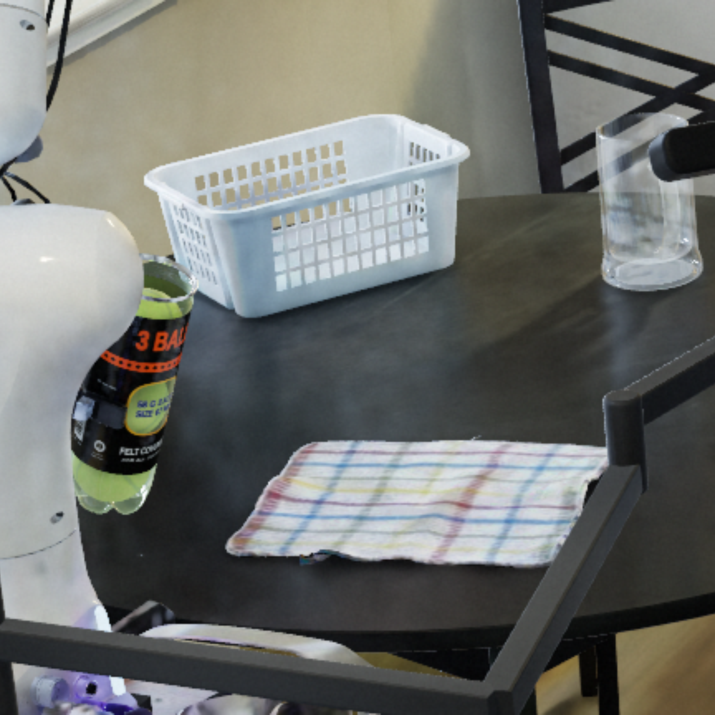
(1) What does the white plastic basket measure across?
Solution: 0.9ft
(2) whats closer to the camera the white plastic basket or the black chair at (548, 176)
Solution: the white plastic basket
